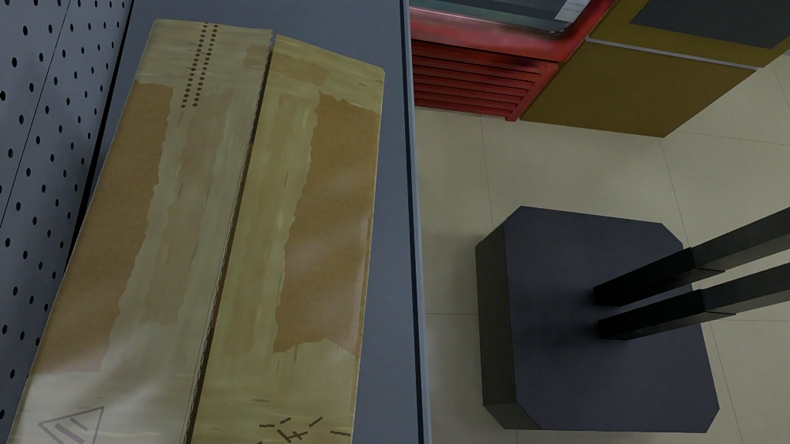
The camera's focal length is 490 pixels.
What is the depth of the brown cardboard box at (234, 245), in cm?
24.8
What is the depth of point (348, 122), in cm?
30.1
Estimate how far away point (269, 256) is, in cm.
25.4
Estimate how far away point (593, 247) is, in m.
1.430
